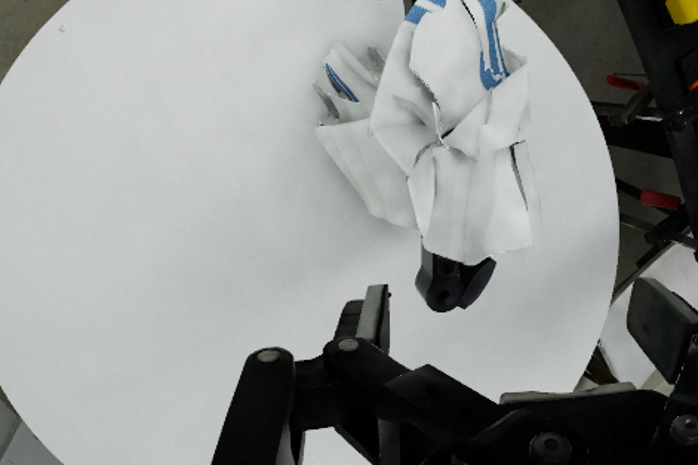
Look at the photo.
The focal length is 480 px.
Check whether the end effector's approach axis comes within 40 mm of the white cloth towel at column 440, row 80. No.
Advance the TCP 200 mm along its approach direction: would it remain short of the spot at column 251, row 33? Yes.
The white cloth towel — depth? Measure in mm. 228
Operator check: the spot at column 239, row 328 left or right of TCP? left
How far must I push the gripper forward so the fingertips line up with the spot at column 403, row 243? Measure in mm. 361
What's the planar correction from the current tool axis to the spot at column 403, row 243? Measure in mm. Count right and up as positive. [-47, -111]
